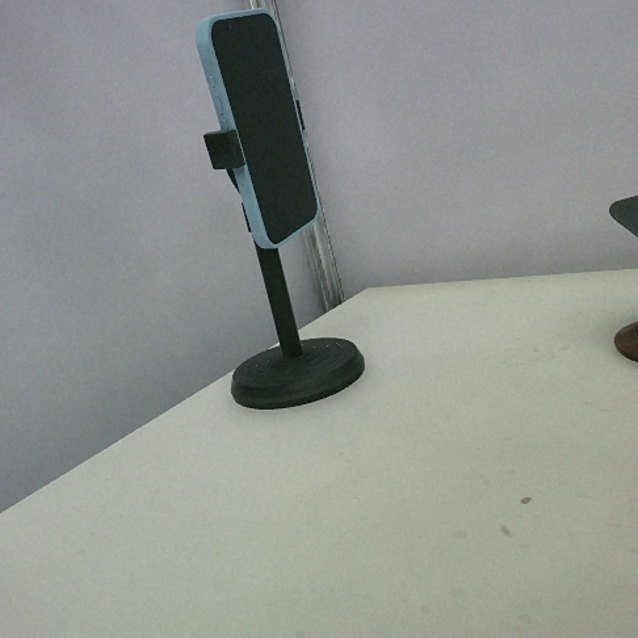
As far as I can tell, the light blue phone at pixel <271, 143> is 37.0 cm from the camera.
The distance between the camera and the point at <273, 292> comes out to 41.6 cm.
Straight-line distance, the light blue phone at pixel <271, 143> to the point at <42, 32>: 24.4 cm.
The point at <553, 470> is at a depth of 25.2 cm.
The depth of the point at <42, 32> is 44.6 cm.
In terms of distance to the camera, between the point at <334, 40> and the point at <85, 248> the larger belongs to the point at <334, 40>.
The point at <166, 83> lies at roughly 54.9 cm from the camera.
